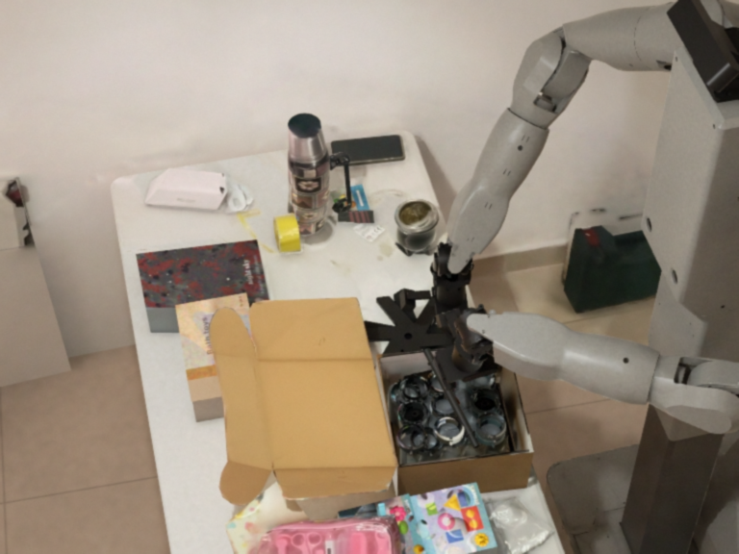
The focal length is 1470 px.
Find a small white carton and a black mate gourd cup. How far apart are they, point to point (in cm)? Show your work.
Small white carton: pixel (177, 185), depth: about 337.1 cm
Black mate gourd cup: pixel (420, 224), depth: about 323.6 cm
Offset across the image: about 55.8 cm
Depth offset = 337.1 - 323.6 = 13.5 cm
Straight-line distance = sqrt(offset across the image^2 + depth offset^2) = sqrt(55.8^2 + 13.5^2) = 57.4 cm
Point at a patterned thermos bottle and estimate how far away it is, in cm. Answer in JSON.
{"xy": [305, 183], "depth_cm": 317.1}
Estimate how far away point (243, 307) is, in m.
3.026
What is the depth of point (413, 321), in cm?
317.1
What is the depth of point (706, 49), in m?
2.103
